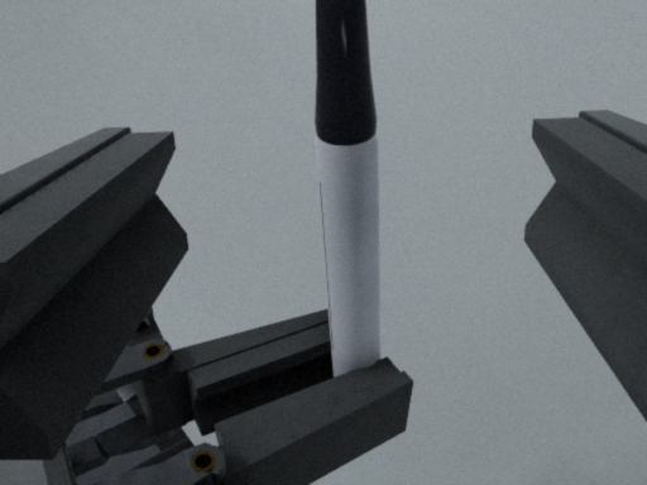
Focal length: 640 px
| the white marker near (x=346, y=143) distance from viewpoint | 0.144 metres. |
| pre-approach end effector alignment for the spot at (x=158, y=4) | Left: 0.139 metres / up: 0.022 metres. |
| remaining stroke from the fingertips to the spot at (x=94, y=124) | 0.379 metres. |
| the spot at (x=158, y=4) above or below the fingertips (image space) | Above. |
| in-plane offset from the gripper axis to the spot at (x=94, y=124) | Left: 0.200 metres / down: 0.066 metres. |
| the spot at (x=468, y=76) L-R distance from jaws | Right: 0.063 metres. |
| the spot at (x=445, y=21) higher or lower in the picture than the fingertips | Higher. |
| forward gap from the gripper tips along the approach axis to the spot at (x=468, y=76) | 0.258 metres. |
